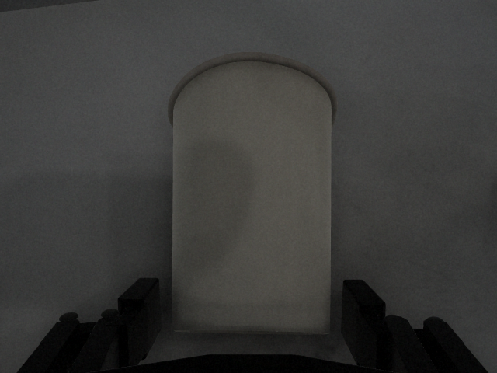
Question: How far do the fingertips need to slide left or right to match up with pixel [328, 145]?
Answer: 2.7 centimeters right

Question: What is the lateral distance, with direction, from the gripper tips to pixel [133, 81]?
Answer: 6.6 centimeters left

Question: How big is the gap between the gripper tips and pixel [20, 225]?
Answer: about 10.4 centimeters

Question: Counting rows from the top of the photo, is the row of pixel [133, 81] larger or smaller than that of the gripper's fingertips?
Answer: smaller

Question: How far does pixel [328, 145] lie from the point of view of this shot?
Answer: about 12.2 centimeters

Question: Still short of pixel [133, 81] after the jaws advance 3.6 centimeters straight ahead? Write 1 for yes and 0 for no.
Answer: 1

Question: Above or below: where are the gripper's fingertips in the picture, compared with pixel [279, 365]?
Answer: above

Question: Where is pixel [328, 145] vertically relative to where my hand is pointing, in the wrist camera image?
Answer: 5.4 centimeters up

